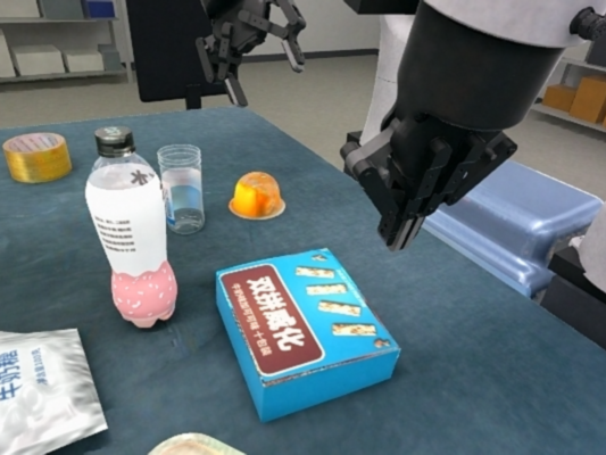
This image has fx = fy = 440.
(1) the clear jar at [179, 172] vs the orange jelly at [256, 190], which is further away
A: the orange jelly B: the clear jar
Solution: A
(2) Looking at this photo, is the surface at [127, 393] farther from the camera than the yellow tape roll at [30, 149]?
A: Yes B: No
Solution: B
(3) The surface at [296, 34] or the surface at [297, 425]: which one is nearer the camera?
A: the surface at [296, 34] B: the surface at [297, 425]
Solution: B
(4) How far is the surface at [109, 437] from where the picture was taken?
A: 369 millimetres B: 603 millimetres
Solution: A
